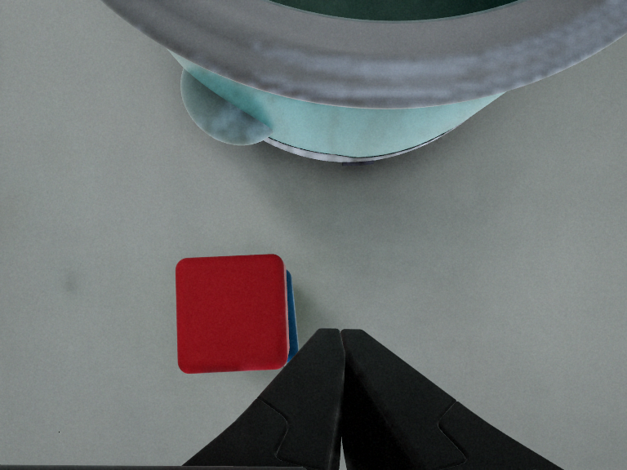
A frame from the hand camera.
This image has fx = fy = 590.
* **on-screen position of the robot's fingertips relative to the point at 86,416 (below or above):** above
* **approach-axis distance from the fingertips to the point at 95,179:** 11cm
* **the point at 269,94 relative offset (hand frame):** 1cm to the left, 5cm up, 2cm forward
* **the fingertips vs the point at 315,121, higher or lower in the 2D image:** lower
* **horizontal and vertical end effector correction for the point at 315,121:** 0cm to the left, 4cm up
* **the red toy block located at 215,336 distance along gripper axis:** 2cm
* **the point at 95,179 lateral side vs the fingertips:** left
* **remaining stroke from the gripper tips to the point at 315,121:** 4cm
